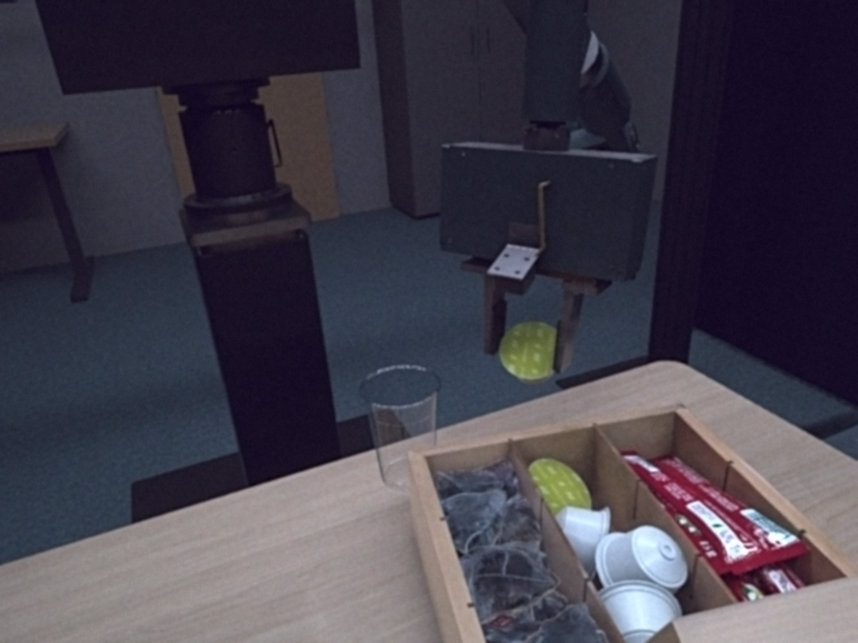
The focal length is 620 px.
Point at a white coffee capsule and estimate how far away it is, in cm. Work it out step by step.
Position in the image: (615, 564)
Opposite edges: (595, 553), (685, 562)
Size in pixels = √((685 − 595)² + (562 − 553)²) = 90 px
Actual size ≈ 5.2 cm
Depth = focal length × actual size / size in pixels = 620 × 5.2 / 90 = 35.8 cm
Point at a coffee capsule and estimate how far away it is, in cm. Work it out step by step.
Position in the image: (531, 361)
Opposite edges: (526, 382), (528, 321)
Size in pixels = √((528 − 526)² + (382 − 321)²) = 61 px
Actual size ≈ 5.2 cm
Depth = focal length × actual size / size in pixels = 620 × 5.2 / 61 = 52.9 cm
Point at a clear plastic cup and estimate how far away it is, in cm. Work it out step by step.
Position in the image: (409, 426)
Opposite edges: (373, 435), (436, 419)
Size in pixels = √((436 − 373)² + (435 − 419)²) = 65 px
Actual size ≈ 5.6 cm
Depth = focal length × actual size / size in pixels = 620 × 5.6 / 65 = 53.4 cm
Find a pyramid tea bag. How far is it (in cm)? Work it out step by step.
Position in the image: (495, 573)
Opposite edges: (470, 587), (542, 566)
Size in pixels = √((542 − 470)² + (587 − 566)²) = 75 px
Actual size ≈ 4.5 cm
Depth = focal length × actual size / size in pixels = 620 × 4.5 / 75 = 37.2 cm
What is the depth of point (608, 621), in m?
0.330
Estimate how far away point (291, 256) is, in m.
0.779
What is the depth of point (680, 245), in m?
1.580
